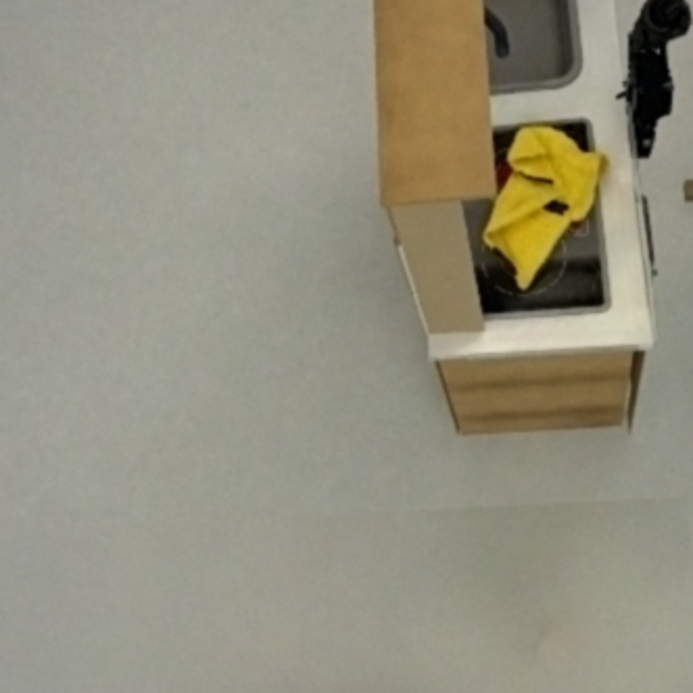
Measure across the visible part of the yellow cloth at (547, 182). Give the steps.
Actual size ≈ 18.9 cm
Edges: (511, 264), (567, 137)
Size in pixels = √((567 - 511)² + (264 - 137)²) = 139 px
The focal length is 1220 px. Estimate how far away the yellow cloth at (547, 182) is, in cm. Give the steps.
Distance from the camera = focal length × actual size / size in pixels = 1220 × 18.9 / 139 = 165.9 cm
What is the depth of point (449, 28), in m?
1.24
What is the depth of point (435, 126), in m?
1.20
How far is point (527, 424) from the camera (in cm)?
201.1
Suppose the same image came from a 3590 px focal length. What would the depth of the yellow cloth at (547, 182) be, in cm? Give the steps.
Distance from the camera = focal length × actual size / size in pixels = 3590 × 18.9 / 139 = 488.1 cm
